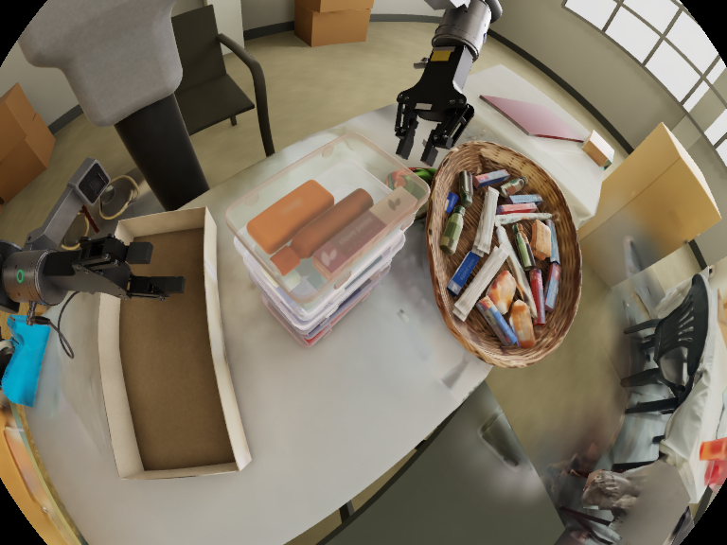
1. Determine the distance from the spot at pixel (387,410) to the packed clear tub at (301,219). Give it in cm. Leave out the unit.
31.6
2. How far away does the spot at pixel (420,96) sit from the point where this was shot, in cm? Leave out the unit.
26.8
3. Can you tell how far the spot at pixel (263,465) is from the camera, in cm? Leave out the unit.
33.4
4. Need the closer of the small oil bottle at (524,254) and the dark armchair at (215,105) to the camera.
small oil bottle
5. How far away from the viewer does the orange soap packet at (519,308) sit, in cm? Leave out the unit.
44.9
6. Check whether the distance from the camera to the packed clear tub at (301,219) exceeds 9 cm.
yes
